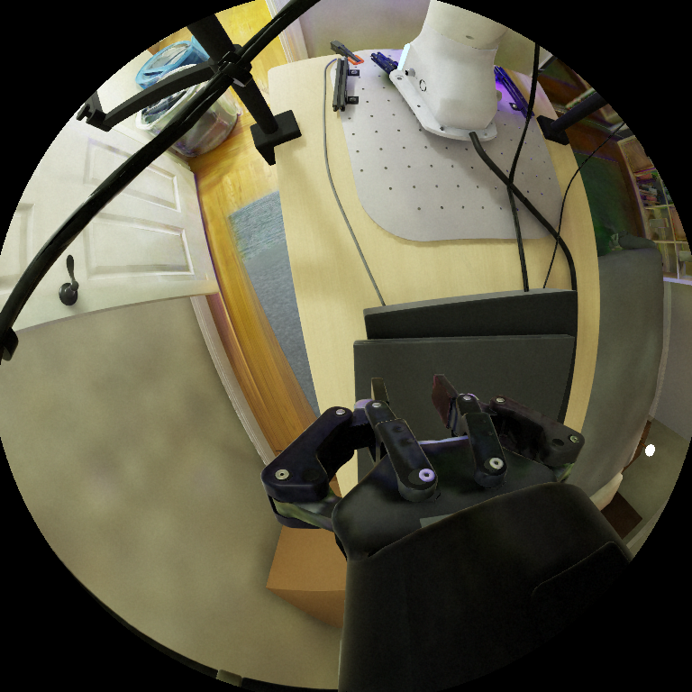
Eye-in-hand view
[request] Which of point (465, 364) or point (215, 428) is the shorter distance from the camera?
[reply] point (465, 364)
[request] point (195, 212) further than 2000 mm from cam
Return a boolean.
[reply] false
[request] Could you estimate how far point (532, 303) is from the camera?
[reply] 273 mm
